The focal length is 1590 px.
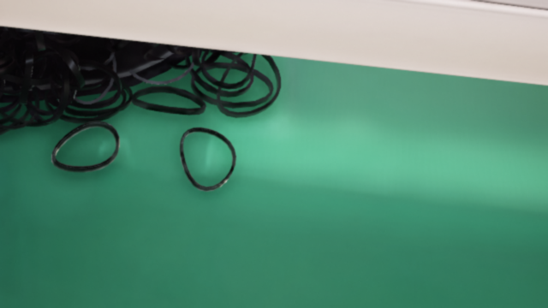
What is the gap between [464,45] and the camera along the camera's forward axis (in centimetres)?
28.8

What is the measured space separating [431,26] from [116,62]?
0.435 metres

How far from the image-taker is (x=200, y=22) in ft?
0.927

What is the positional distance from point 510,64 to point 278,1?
4.9cm

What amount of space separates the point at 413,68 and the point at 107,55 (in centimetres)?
41.8

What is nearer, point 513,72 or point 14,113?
point 513,72

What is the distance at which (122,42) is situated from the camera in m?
0.685

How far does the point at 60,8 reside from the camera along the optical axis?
279 millimetres

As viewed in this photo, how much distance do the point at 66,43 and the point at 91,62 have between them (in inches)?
0.52

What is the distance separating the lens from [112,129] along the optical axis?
27.50 inches

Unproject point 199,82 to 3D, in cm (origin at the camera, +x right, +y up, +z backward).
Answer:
(-3.4, 3.2, -71.6)

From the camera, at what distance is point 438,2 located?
0.895ft

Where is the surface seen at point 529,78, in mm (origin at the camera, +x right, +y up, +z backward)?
(48, 14, -301)

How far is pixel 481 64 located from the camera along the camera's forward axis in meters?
0.295

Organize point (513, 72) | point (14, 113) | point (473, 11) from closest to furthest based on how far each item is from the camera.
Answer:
1. point (473, 11)
2. point (513, 72)
3. point (14, 113)

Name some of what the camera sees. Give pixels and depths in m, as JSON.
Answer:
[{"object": "loose rubber ring", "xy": [93, 168], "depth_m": 0.691}]

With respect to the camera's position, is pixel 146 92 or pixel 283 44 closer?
pixel 283 44

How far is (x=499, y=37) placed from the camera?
0.933ft
